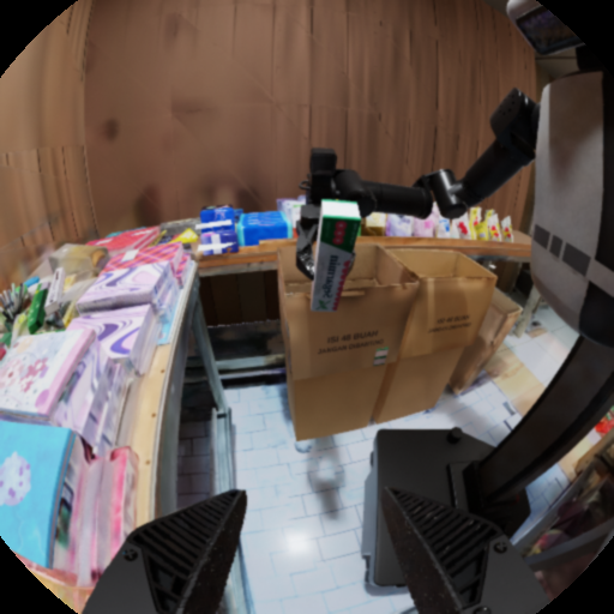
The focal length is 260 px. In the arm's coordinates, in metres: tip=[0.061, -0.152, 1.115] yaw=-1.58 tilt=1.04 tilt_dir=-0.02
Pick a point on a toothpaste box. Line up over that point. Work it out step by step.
Toothpaste box: pixel (331, 284)
Going straight down, the gripper lands at: (303, 563)
Gap right in the picture ≈ 0.033 m
Gap up in the picture ≈ 0.300 m
Picture right, in the arm's axes = (cos(yaw), sin(yaw)) = (cos(-1.58), sin(-1.58)) = (-0.009, -1.000)
Picture up, in the arm's axes = (-sin(yaw), cos(yaw)) = (1.000, -0.009)
Move = gap right × picture right + gap up × picture up = 0.033 × (-0.009, -1.000) + 0.300 × (1.000, -0.009) = (0.300, -0.036) m
New position = tip + move = (0.061, -0.152) + (0.300, -0.036) = (0.361, -0.188) m
Distance to move = √(0.300² + (-0.036)²) = 0.302 m
Already lined up (within 0.02 m)? 0.302 ≥ 0.02, so no
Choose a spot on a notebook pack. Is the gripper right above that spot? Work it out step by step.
Notebook pack: pixel (65, 411)
Going straight down, the gripper lands at: (303, 563)
Gap right in the picture ≈ -0.291 m
Gap up in the picture ≈ 0.065 m
Picture right, in the arm's axes = (cos(yaw), sin(yaw)) = (cos(-1.58), sin(-1.58)) = (-0.009, -1.000)
Picture up, in the arm's axes = (-sin(yaw), cos(yaw)) = (1.000, -0.009)
Move = gap right × picture right + gap up × picture up = -0.291 × (-0.009, -1.000) + 0.065 × (1.000, -0.009) = (0.068, 0.290) m
New position = tip + move = (0.061, -0.152) + (0.068, 0.290) = (0.129, 0.138) m
Distance to move = √(0.068² + 0.290²) = 0.298 m
Lined up (within 0.02 m)? 0.298 ≥ 0.02, so no
